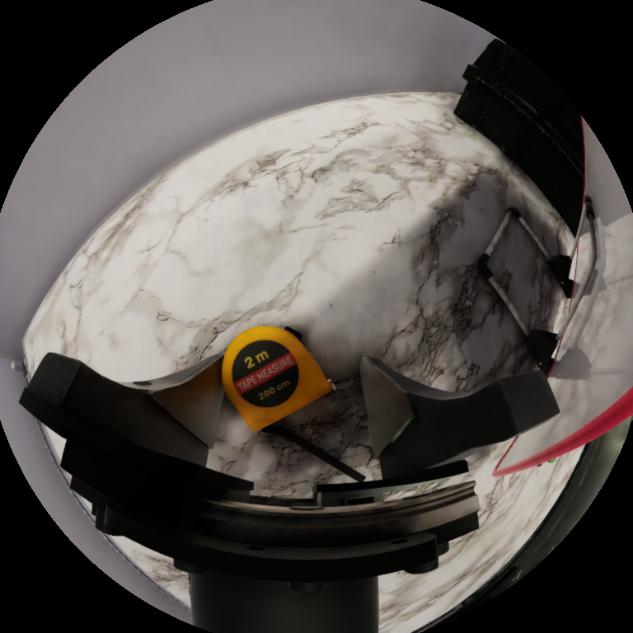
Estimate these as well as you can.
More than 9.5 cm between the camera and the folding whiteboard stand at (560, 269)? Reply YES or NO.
YES
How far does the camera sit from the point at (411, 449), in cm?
About 7.5 cm from the camera.
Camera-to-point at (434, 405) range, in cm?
6.4 cm.
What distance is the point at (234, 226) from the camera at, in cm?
Around 17.2 cm.
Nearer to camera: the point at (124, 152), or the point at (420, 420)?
That's the point at (420, 420).
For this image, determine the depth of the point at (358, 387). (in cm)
Approximately 15.2 cm.
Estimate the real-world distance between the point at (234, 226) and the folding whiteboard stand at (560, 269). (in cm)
About 40.8 cm apart.
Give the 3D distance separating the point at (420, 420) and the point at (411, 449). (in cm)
About 1.5 cm apart.
